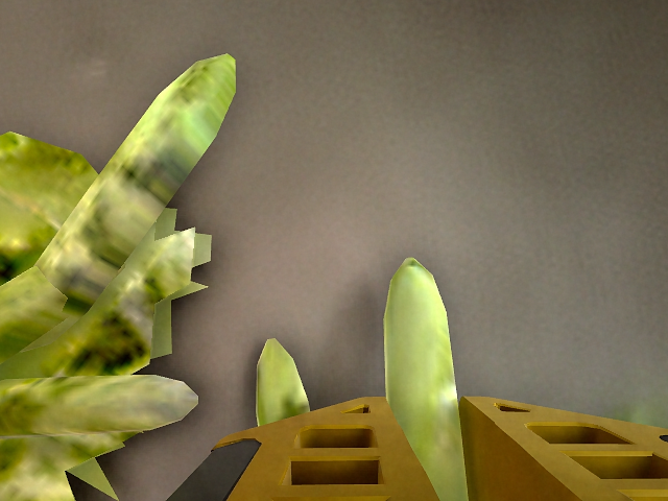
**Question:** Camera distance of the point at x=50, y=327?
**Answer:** 0.093 meters.

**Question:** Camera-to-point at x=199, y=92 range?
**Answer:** 0.092 meters.

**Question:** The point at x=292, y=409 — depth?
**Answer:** 0.101 meters.

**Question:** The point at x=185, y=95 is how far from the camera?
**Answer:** 0.091 meters.

